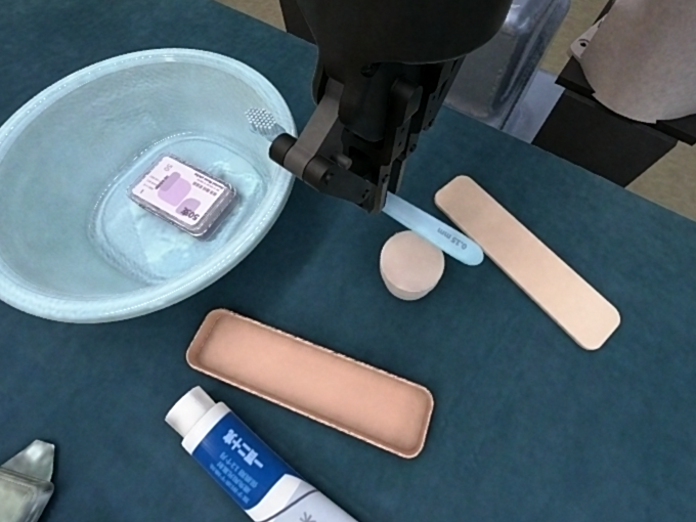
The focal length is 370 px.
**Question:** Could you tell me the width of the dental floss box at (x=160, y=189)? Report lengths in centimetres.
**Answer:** The dental floss box at (x=160, y=189): about 6.1 cm.

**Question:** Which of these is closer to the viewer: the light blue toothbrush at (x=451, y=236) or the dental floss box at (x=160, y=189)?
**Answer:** the light blue toothbrush

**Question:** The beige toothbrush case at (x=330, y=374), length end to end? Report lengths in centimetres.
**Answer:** It's 20.8 cm long.

